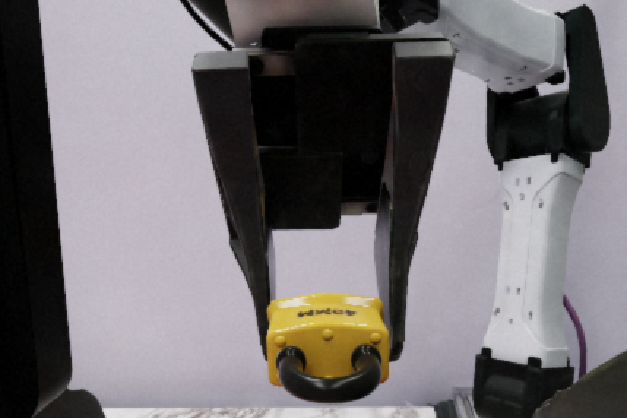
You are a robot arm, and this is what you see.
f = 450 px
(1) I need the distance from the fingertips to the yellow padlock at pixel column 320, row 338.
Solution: 51 millimetres
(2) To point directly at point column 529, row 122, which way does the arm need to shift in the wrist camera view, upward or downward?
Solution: up
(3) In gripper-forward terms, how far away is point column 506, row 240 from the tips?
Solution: 333 millimetres
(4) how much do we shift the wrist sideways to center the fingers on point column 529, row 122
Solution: right 205 millimetres
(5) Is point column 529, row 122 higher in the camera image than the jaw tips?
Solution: yes
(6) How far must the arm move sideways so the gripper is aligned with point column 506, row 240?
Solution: right 188 millimetres
